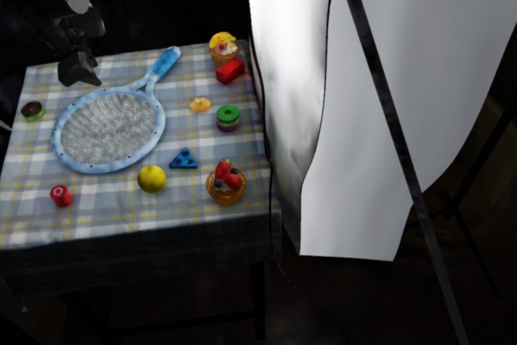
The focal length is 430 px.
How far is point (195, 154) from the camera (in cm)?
82.9
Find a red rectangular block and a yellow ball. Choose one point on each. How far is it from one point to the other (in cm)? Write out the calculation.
Red rectangular block: at (232, 65), depth ≈ 94.4 cm
Yellow ball: at (149, 183), depth ≈ 74.7 cm
Offset in the image plane ≈ 28.4 cm
Depth offset = 94.4 - 74.7 = 19.7 cm
Distance = sqrt(offset in the image plane^2 + depth offset^2) = sqrt(28.4^2 + 19.7^2) = 34.6 cm
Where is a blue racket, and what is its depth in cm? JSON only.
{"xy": [172, 55], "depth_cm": 99.6}
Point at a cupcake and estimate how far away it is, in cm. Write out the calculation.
Position in the image: (227, 191)
Opposite edges: (211, 171), (241, 198)
Size in the image = sqrt((241 - 211)^2 + (198 - 171)^2) = 40 px
Physical size ≈ 6.9 cm
Distance from the camera = focal length * physical size / size in the image = 430 * 6.9 / 40 = 74.2 cm
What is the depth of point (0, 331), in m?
0.98
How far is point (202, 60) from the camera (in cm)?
101.2
